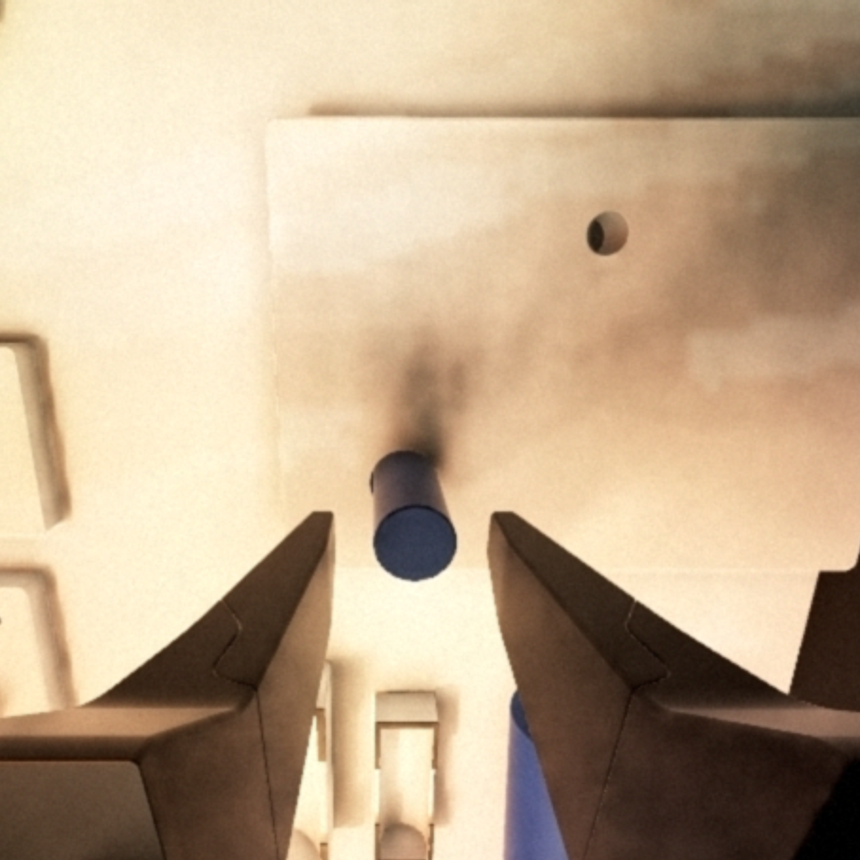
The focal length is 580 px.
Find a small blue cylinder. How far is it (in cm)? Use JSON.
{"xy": [404, 552], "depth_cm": 11.0}
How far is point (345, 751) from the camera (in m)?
0.184
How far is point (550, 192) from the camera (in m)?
0.124
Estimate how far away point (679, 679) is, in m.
0.061
